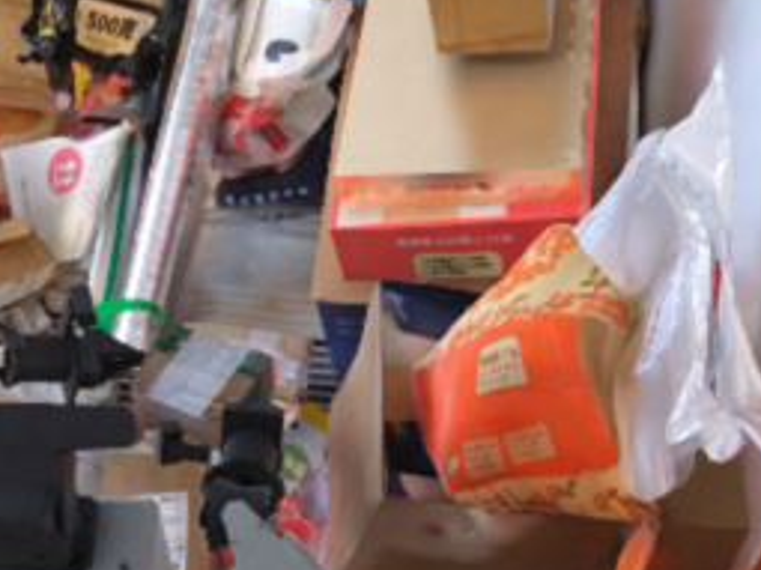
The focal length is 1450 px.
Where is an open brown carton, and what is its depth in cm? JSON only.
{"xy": [389, 556], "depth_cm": 158.4}
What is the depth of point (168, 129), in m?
2.01
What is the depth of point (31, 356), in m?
1.63
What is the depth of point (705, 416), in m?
1.23
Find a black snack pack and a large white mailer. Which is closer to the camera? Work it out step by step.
Black snack pack: pixel (123, 16), depth ≈ 196.1 cm
Large white mailer: pixel (684, 353), depth ≈ 128.0 cm
Depths: 128.0 < 196.1
Answer: large white mailer
